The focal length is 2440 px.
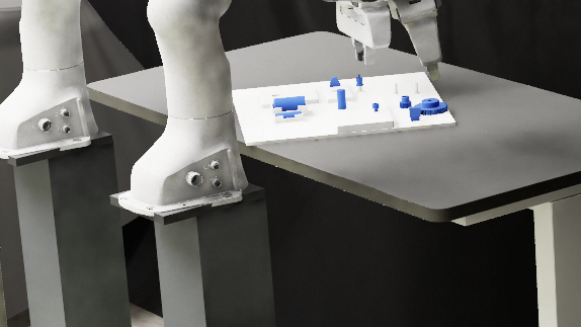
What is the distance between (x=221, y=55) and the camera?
4032 mm

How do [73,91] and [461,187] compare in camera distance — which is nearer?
[461,187]

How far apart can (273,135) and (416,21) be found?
44.1cm

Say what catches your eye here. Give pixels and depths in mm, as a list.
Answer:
- blue toothed disc [434,103]: 4506 mm
- blue thick cylinder [289,105]: 4551 mm

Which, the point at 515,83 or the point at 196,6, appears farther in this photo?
the point at 515,83

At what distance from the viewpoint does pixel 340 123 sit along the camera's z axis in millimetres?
4440

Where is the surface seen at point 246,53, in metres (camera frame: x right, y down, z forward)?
(-0.092, -0.230, 5.091)

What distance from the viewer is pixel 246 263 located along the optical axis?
13.557ft

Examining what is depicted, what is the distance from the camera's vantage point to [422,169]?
13.750 feet

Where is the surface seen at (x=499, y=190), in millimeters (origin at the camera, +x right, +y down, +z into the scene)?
(347, 45, 4041)

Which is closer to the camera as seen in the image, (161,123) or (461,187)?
(461,187)

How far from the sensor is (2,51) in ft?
18.96

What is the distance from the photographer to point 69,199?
4496 millimetres

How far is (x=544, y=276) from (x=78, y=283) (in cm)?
91.0

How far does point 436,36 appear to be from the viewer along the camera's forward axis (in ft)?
13.53

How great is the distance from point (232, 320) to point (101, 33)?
1.91 metres

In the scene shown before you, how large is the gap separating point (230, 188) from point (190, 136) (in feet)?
0.37

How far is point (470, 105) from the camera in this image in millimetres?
4565
